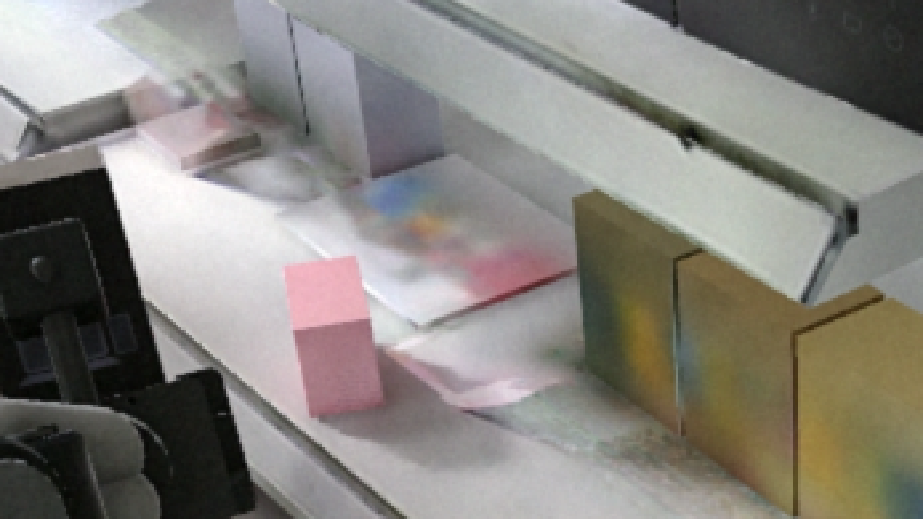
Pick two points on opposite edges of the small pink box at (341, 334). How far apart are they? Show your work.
Physical span ~ 4.1 cm
Opposite edges: (295, 342), (372, 329)
Span in pixels = sqrt((372 - 295)**2 + (342 - 329)**2) = 78 px
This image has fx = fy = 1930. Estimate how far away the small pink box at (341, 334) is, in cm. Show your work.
Distance from the camera = focal length * physical span / span in pixels = 1930 * 4.1 / 78 = 101.4 cm
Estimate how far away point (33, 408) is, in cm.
73.7
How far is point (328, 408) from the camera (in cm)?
105.9
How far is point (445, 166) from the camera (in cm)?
130.2
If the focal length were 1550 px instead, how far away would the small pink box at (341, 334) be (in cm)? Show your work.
Distance from the camera = focal length * physical span / span in pixels = 1550 * 4.1 / 78 = 81.5 cm
